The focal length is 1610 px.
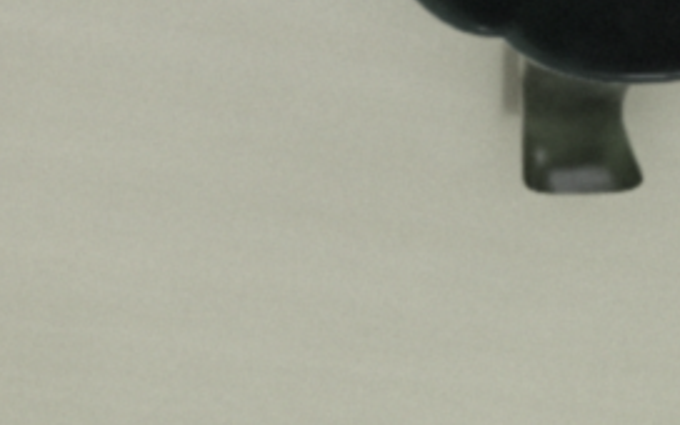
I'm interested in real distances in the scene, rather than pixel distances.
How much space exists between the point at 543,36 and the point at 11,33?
0.238 ft

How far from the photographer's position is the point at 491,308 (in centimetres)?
27.4

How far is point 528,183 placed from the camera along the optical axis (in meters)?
0.218

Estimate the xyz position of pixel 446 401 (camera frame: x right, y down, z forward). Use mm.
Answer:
(20, 35, 303)

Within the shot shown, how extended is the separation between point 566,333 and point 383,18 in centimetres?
9.3

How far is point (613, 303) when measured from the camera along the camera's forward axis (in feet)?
0.898

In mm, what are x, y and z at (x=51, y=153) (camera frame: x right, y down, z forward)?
(-42, -8, 230)

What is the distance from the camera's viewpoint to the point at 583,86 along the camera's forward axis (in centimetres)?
20.1

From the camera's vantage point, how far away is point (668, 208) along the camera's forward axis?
0.818 feet

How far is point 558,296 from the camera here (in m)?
0.271

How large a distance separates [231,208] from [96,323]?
0.043 metres

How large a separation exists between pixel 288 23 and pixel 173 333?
86mm

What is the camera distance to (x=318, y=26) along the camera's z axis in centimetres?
20.8

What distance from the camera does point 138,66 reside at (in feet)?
0.702

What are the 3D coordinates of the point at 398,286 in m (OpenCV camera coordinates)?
(0.010, 0.012, 0.266)

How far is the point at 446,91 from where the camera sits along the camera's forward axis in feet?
0.727
